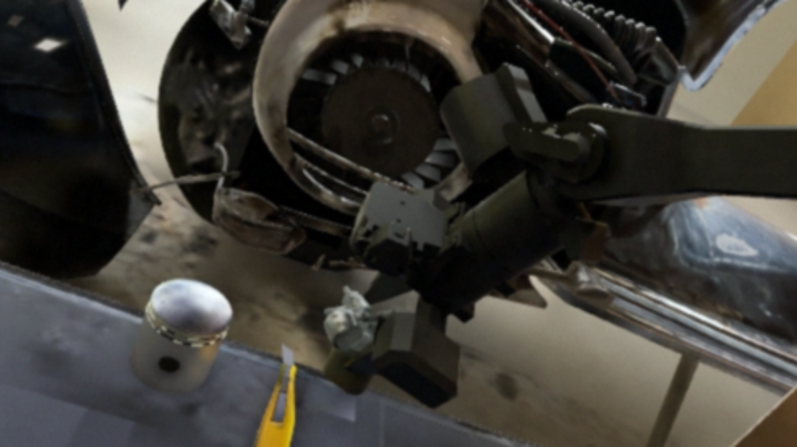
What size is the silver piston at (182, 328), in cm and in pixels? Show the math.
Physical size ~ 8.4 cm
Endpoints: (158, 390), (201, 281)
Size in pixels = sqrt((201 - 158)**2 + (390 - 281)**2) = 117 px
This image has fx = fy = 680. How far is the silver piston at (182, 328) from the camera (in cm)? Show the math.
Distance from the camera = focal length * physical size / size in pixels = 680 * 8.4 / 117 = 48.8 cm
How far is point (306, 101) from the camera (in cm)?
69.0
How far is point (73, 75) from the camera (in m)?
0.600
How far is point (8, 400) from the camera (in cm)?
43.3
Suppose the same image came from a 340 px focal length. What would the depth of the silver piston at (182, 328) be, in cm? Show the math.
Distance from the camera = focal length * physical size / size in pixels = 340 * 8.4 / 117 = 24.4 cm
